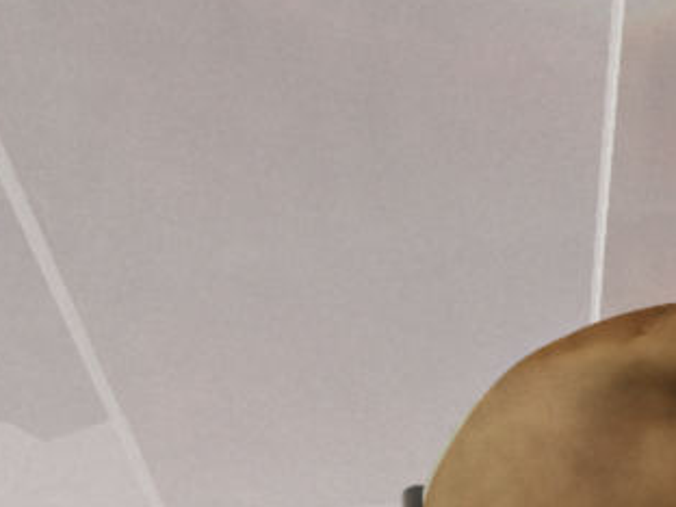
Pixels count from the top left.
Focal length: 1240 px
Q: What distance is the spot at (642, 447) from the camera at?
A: about 11.5 cm
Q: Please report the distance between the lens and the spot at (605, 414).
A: about 12.3 cm
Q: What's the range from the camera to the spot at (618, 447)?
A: about 11.8 cm
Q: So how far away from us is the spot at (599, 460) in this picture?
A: about 11.8 cm
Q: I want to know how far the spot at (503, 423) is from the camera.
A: about 13.0 cm
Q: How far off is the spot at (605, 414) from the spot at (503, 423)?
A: about 1.2 cm
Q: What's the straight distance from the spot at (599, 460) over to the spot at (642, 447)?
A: about 0.5 cm
